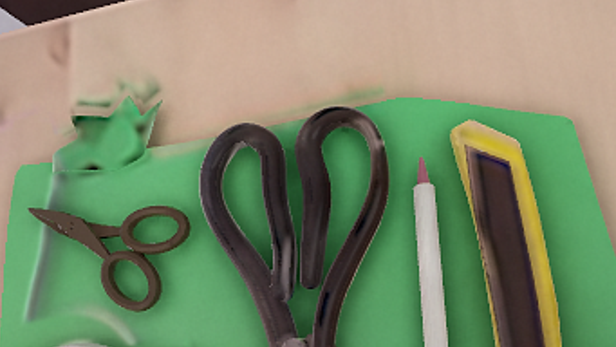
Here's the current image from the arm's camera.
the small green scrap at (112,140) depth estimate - 265 mm
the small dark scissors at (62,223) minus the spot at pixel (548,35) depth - 38 mm
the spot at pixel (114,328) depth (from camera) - 231 mm
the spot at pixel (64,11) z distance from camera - 747 mm
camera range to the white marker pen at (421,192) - 194 mm
